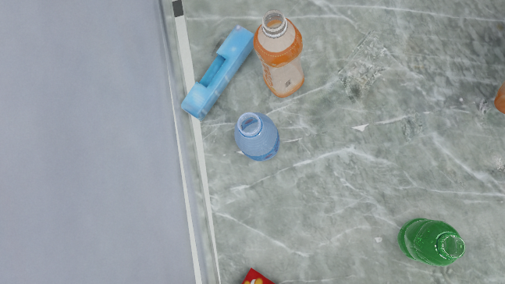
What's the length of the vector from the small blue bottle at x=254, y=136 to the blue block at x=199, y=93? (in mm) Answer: 178
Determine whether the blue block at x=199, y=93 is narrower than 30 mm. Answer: no
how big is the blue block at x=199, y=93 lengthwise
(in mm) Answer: 171
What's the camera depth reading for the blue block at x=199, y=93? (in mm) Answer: 665
